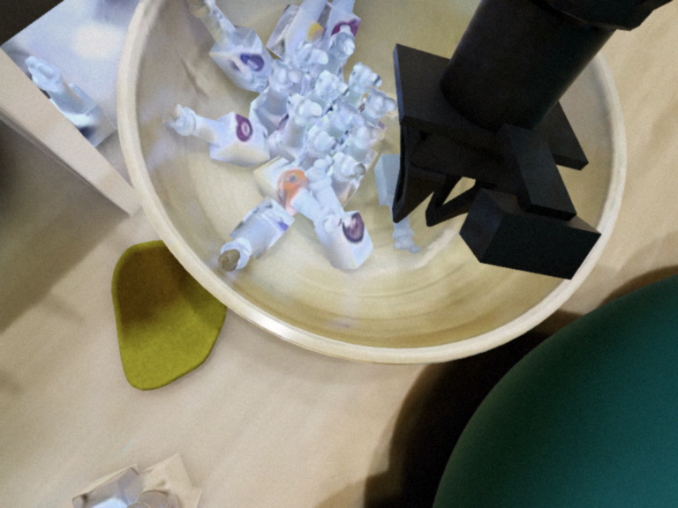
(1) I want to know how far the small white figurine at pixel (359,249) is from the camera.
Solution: Looking through the camera, the small white figurine at pixel (359,249) is about 26.9 centimeters away.
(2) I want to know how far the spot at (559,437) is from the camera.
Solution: Looking through the camera, the spot at (559,437) is about 13.3 centimeters away.
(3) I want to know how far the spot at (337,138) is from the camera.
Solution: Looking through the camera, the spot at (337,138) is about 27.2 centimeters away.
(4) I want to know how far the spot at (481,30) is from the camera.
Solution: Looking through the camera, the spot at (481,30) is about 17.4 centimeters away.
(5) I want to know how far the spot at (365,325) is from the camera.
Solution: Looking through the camera, the spot at (365,325) is about 23.6 centimeters away.
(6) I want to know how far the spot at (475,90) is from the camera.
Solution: Looking through the camera, the spot at (475,90) is about 18.6 centimeters away.
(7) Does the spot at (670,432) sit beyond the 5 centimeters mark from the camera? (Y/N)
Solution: Y
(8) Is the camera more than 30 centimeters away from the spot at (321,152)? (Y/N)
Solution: N
